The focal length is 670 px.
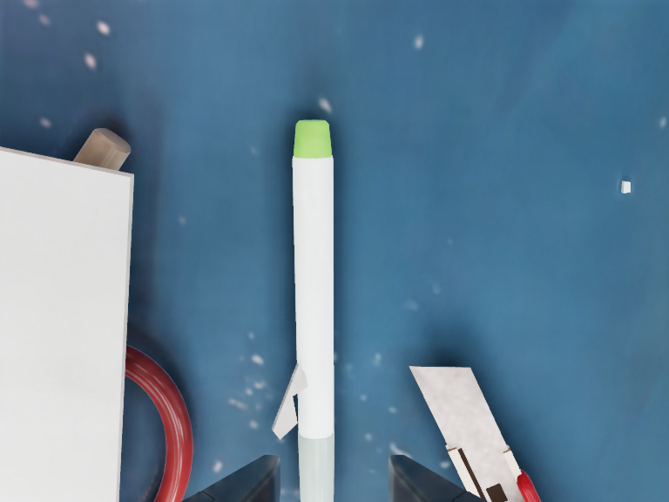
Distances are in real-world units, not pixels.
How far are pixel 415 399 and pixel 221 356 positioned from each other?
0.209 ft

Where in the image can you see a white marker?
(316, 238)

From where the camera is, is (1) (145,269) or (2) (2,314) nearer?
(2) (2,314)

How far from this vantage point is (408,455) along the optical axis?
0.220m

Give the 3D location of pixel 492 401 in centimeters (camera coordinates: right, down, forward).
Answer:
(5.1, 4.9, 21.5)

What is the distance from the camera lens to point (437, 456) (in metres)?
0.220

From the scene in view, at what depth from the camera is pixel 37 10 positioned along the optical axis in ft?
0.607

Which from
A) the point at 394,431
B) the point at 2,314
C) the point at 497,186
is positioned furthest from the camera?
the point at 394,431

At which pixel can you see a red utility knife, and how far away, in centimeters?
(484, 460), 21.2 centimeters

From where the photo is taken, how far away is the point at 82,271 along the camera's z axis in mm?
169

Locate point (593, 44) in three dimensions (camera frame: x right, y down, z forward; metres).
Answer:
(0.073, -0.058, 0.187)

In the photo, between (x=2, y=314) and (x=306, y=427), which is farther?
(x=306, y=427)

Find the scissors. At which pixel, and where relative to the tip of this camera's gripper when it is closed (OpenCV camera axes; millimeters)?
(168, 411), offset (-51, -5, 36)

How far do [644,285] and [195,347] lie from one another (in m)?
0.141

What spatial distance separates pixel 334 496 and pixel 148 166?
0.407 ft

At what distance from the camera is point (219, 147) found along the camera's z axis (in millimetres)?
195

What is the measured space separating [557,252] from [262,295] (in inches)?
3.59

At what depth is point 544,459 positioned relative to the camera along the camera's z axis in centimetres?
22.0

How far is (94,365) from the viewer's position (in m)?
0.178

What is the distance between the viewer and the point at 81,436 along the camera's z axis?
0.186m
